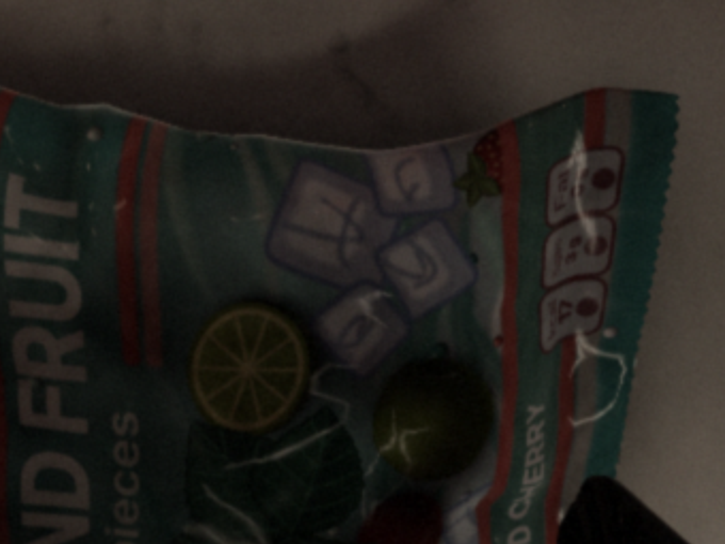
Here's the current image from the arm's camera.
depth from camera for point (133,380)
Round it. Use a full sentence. The range from the camera to point (133,380) is 10 cm.
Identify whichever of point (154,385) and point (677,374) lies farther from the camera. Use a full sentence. Given point (154,385) and point (677,374), the farther one from the lens is point (677,374).
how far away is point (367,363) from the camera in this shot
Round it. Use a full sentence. Point (367,363) lies at roughly 11 cm from the camera.
